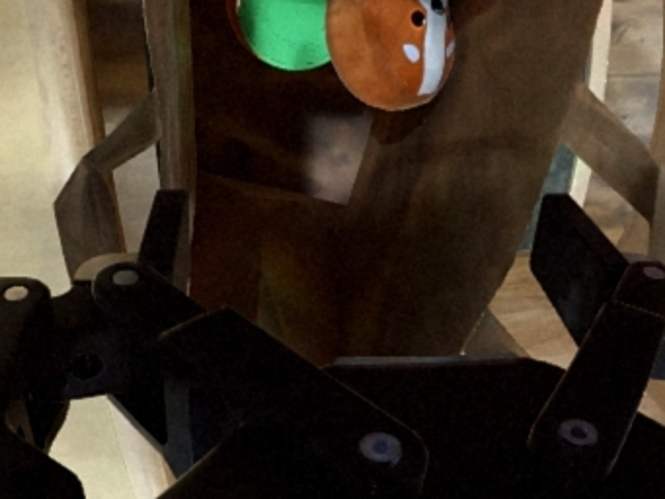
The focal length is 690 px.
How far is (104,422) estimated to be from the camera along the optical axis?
15.34 inches

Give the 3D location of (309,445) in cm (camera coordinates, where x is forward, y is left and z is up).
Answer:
(8.0, 0.2, -2.3)

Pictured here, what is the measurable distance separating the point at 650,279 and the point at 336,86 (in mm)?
510

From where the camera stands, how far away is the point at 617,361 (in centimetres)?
9.7

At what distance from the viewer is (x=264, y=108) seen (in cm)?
61.2

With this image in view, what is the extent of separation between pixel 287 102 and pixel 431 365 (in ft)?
1.746

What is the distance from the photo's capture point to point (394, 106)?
364 mm

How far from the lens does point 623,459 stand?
3.42 inches

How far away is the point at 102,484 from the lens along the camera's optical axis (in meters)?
0.420

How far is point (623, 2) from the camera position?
1.036m

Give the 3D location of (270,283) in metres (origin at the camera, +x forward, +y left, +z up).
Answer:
(0.397, 0.036, -0.020)

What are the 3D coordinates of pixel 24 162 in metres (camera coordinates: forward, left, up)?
(0.302, 0.146, 0.039)

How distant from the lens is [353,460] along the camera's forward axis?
0.254 feet

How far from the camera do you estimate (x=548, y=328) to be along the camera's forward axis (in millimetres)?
1369

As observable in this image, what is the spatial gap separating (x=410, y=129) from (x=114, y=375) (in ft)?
1.247

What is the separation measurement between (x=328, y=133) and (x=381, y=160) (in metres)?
0.109
